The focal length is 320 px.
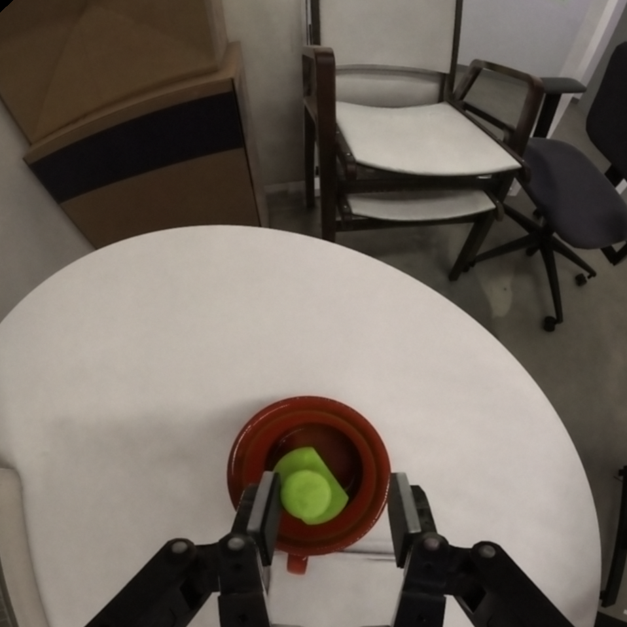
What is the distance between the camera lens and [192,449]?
9.38 inches

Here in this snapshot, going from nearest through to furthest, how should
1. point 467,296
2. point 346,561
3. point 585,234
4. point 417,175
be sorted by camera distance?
point 346,561 < point 417,175 < point 585,234 < point 467,296

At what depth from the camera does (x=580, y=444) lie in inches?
33.32

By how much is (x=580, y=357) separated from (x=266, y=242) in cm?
135.2

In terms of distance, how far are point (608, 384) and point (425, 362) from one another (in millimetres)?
1363

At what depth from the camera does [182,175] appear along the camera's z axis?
2.327 ft

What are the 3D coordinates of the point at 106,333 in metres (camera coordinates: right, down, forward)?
(-0.217, 0.016, 0.288)

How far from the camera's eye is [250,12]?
619 mm

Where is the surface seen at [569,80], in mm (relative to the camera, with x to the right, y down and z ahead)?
(882, -866, 667)

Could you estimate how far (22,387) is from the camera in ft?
0.87

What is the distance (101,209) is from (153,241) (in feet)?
1.98

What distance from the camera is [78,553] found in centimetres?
19.0

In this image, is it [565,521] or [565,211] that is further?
[565,211]

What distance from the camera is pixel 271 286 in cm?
30.2

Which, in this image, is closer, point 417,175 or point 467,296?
point 417,175

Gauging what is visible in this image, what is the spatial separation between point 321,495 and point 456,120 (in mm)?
995

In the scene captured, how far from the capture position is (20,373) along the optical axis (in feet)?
0.89

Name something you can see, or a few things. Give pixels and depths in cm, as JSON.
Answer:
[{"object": "office chair", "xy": [554, 182], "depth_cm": 73.9}]
